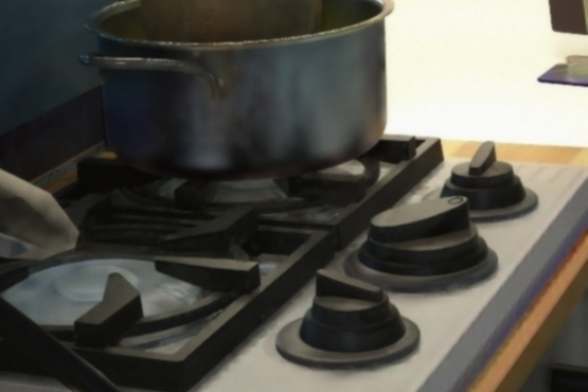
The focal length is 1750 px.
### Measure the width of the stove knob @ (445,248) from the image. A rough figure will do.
5 centimetres

